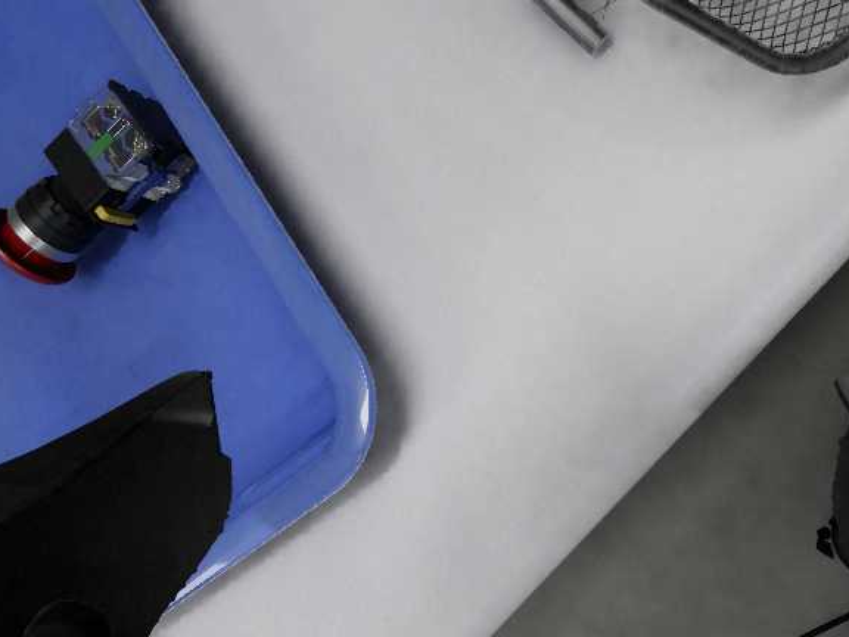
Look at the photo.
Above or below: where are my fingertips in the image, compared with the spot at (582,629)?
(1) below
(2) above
(2)
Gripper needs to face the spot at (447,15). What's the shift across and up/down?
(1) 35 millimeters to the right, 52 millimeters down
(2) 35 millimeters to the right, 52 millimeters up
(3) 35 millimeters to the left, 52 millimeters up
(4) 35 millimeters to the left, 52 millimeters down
(3)
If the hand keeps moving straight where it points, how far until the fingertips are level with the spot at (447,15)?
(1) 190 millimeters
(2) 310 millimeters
(1)
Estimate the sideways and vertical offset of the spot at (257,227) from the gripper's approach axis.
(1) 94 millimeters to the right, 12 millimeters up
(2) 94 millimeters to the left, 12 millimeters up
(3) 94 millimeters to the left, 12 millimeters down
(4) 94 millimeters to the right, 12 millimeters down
(3)
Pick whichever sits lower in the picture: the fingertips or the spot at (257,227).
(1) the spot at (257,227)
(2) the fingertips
(2)
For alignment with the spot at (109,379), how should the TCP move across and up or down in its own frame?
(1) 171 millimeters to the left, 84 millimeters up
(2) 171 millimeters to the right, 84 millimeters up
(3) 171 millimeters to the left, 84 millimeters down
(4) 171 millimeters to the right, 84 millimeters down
(3)
